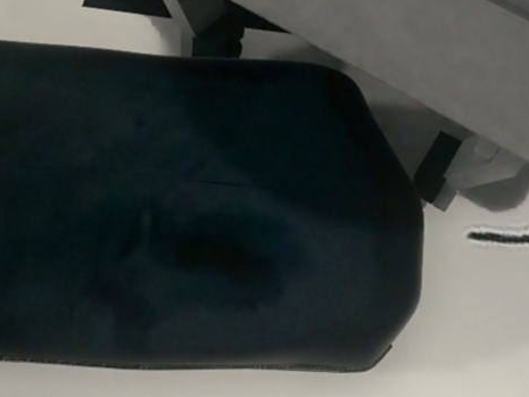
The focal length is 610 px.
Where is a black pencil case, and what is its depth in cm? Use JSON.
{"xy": [0, 244], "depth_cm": 16.6}
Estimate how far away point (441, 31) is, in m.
0.145
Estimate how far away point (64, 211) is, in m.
0.168
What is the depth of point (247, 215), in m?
0.159
